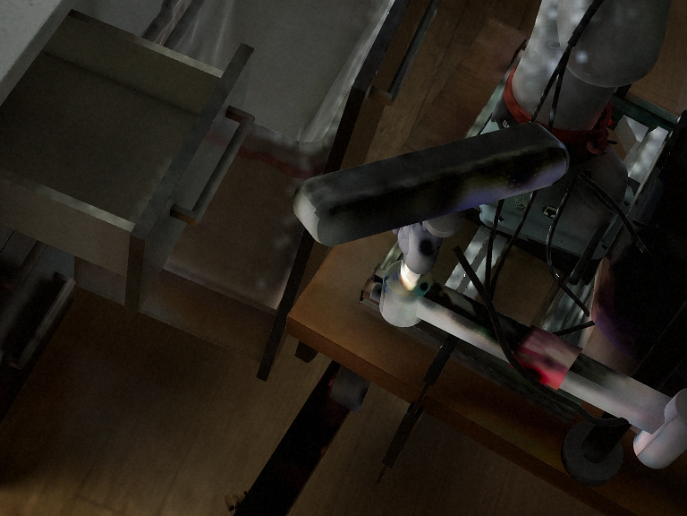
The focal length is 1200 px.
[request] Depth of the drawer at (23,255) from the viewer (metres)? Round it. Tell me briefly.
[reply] About 1.7 m from the camera.
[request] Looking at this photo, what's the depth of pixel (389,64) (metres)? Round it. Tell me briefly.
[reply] Pixel (389,64) sits about 1.7 m away.
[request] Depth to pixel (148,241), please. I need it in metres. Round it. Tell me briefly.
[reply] 1.3 m, roughly.
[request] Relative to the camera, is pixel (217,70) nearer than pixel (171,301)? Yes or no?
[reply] yes
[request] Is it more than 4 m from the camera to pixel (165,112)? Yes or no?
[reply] no
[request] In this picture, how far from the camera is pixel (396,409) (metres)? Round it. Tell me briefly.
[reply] The depth is 2.2 m.
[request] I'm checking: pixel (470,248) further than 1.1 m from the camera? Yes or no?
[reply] yes
